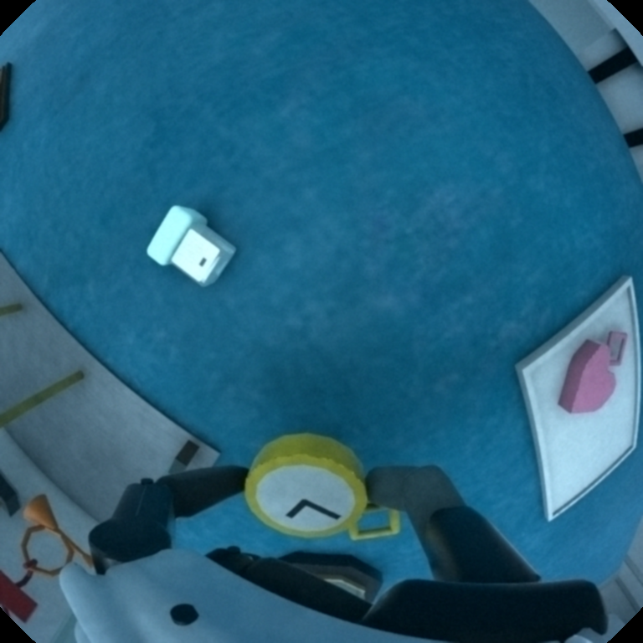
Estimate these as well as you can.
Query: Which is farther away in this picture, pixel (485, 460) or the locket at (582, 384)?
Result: Pixel (485, 460) is the farther one.
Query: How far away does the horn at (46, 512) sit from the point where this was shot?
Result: I'd say 10.0 cm.
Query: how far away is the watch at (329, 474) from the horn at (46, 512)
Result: About 19.1 cm, straight-line.
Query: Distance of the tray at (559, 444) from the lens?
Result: I'd estimate 14.3 cm.
